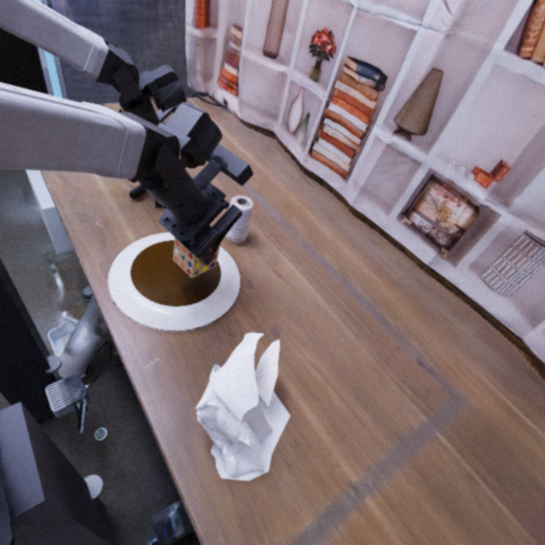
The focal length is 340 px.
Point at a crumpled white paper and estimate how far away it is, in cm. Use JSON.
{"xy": [243, 451], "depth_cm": 46.6}
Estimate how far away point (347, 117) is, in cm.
86.5
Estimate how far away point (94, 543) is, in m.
0.765
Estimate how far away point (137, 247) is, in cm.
70.3
